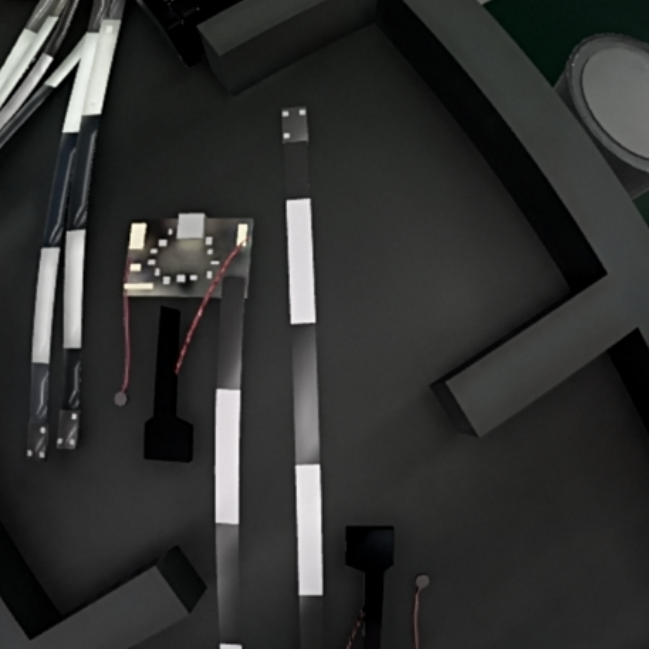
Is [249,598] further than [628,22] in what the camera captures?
No

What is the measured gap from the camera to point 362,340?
0.479ft

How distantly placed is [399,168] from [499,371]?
6.5 cm

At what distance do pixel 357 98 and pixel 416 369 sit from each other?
0.081m

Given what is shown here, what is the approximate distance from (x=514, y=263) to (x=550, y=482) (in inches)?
2.45

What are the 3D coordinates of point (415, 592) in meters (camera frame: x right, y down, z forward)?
(0.025, 0.074, 0.137)

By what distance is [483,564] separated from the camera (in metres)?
0.138

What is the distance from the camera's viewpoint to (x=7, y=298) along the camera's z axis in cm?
15.1

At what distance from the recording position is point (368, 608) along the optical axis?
13.4cm

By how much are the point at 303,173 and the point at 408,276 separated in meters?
0.041

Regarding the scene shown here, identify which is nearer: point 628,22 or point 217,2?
point 217,2

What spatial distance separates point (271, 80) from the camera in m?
0.155

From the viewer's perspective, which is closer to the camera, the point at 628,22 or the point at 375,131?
the point at 375,131

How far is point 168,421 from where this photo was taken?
0.141 metres

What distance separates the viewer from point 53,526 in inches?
5.65

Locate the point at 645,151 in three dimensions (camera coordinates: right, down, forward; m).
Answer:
(0.189, -0.110, 0.280)

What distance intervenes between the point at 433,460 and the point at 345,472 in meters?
0.024

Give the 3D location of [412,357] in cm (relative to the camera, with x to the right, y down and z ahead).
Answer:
(2.3, 0.9, 14.5)

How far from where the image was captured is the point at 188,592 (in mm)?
127

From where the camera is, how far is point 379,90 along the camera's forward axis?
15.3 centimetres

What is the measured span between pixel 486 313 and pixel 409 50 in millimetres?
81
